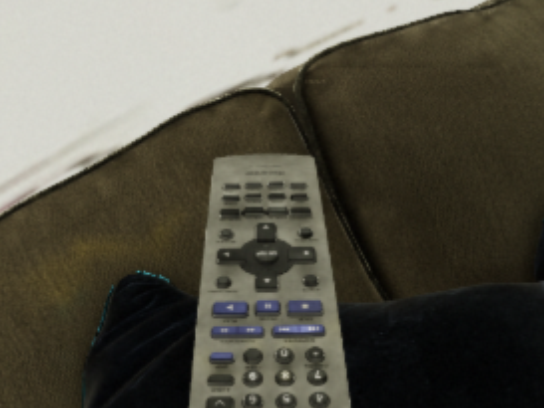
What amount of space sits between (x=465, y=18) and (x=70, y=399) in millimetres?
551

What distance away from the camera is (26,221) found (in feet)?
1.35

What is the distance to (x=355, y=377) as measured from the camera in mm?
274

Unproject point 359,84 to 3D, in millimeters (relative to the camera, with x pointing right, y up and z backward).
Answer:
(82, 111, -488)

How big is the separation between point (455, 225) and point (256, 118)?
0.21 m

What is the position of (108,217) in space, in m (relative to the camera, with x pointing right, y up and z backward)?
(-0.133, -0.011, -0.423)

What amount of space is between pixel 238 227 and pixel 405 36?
38.5 cm

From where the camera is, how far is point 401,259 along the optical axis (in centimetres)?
49.8

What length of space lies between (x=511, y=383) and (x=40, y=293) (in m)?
0.34

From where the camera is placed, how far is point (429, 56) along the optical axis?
1.658 ft

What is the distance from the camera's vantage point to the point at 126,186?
1.436 feet

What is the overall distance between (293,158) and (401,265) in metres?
0.27

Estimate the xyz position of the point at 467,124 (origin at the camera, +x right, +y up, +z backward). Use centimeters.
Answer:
(18.7, 7.7, -48.9)

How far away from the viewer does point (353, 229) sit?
0.51 meters

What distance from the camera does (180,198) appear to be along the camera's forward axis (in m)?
0.44

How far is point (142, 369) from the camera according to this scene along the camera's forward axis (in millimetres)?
322

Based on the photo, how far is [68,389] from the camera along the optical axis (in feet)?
1.25

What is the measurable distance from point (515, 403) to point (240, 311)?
0.15 metres
